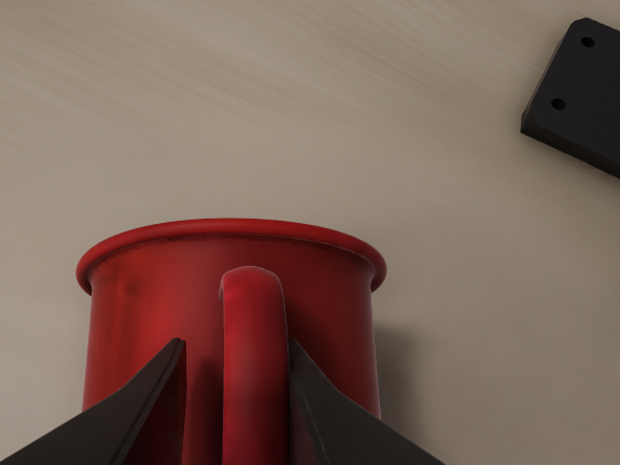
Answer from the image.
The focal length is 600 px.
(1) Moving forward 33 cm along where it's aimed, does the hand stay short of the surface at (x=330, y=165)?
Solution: no
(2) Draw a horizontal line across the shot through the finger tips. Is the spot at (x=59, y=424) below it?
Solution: Yes.
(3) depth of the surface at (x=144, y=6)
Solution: 27.9 cm.
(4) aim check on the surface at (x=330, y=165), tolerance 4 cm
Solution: no
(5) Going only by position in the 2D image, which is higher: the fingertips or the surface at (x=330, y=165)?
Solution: The surface at (x=330, y=165).
